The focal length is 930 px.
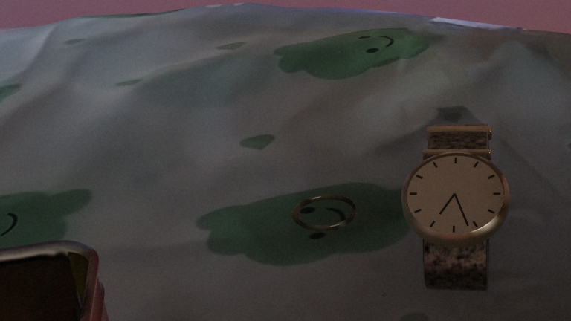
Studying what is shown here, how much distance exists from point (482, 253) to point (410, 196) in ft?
0.074

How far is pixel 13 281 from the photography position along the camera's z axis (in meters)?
0.216

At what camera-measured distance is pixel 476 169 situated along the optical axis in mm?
239

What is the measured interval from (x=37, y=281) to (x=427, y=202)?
3.82 inches

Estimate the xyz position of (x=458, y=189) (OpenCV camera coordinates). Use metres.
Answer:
(0.044, 0.007, 0.236)

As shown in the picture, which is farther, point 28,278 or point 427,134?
point 427,134

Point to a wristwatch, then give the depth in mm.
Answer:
(454, 230), 229 mm

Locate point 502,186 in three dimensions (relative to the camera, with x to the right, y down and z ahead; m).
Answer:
(0.055, 0.007, 0.234)

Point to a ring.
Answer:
(310, 227)

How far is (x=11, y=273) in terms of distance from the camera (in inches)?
8.47

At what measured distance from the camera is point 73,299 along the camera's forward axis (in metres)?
0.220

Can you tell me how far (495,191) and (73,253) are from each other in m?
0.104

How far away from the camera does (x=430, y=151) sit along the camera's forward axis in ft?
0.815

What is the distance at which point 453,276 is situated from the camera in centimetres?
23.5

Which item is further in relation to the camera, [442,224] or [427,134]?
[427,134]

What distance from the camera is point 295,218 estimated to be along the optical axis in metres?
0.293

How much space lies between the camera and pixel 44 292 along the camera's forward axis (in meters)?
0.218
